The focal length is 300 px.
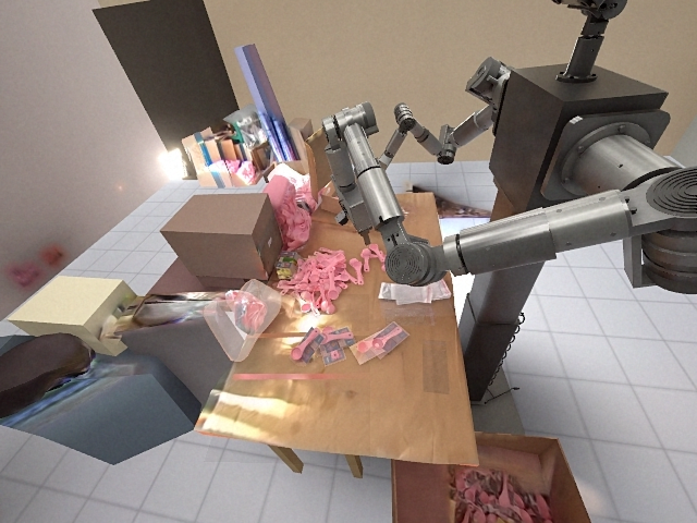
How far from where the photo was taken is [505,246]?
0.45 m

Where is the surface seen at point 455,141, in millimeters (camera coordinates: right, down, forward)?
(448, -502, 1231)

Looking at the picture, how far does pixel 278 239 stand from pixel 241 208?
192 mm

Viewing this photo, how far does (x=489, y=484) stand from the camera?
1159 mm

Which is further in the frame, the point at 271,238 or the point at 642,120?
the point at 271,238

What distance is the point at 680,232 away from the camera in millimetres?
373

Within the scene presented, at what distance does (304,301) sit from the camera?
1.04 metres

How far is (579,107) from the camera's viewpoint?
531 millimetres

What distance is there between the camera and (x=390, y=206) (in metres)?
0.52

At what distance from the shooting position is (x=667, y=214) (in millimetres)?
362

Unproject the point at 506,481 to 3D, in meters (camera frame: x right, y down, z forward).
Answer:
(0.618, 0.856, 1.150)

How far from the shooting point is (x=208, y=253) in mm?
1013

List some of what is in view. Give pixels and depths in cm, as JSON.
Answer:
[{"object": "brown cardboard box", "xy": [550, 462], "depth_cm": 113.1}, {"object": "packaged pink spoon", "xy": [366, 353], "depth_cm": 87.2}]

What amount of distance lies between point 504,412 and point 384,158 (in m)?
1.39

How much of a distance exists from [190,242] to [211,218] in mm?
108

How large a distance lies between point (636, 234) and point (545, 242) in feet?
0.34

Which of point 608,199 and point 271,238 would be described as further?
point 271,238
